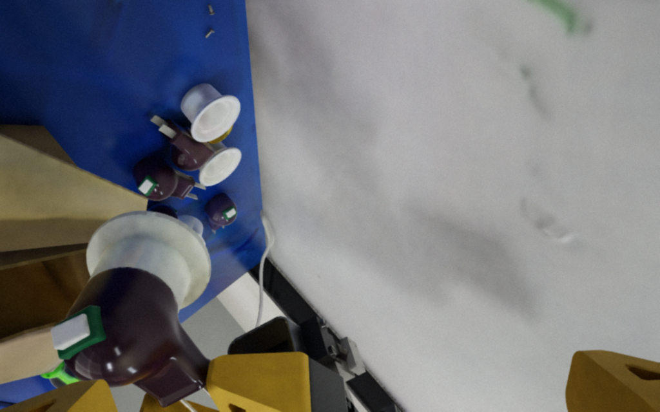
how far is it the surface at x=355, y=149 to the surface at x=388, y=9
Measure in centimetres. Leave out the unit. 13.8
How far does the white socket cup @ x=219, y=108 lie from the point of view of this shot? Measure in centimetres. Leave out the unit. 42.5
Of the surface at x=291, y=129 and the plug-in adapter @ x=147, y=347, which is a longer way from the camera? surface at x=291, y=129
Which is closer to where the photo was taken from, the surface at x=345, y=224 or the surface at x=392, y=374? surface at x=345, y=224
